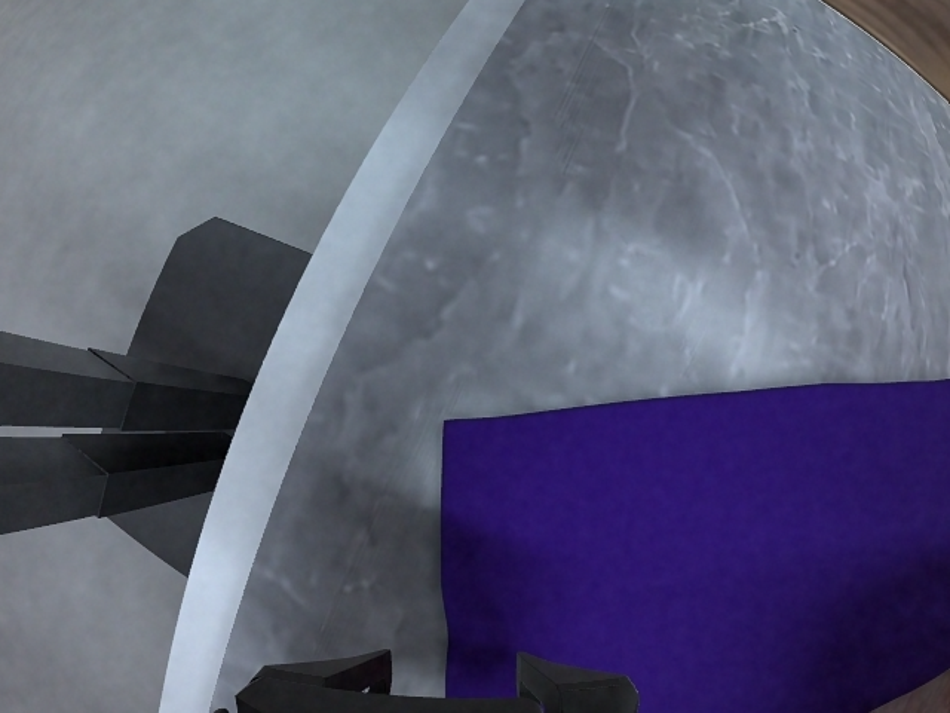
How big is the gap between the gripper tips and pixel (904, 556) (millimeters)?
252

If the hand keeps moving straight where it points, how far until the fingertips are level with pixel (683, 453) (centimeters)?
1.1

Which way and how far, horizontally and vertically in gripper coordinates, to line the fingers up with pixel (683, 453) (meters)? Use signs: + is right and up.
0.094, 0.083

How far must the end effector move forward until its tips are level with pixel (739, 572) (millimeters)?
13

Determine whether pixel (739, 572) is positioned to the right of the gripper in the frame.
yes

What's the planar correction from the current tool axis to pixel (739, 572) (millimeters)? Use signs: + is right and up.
127, 26

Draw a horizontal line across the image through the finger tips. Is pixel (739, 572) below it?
no

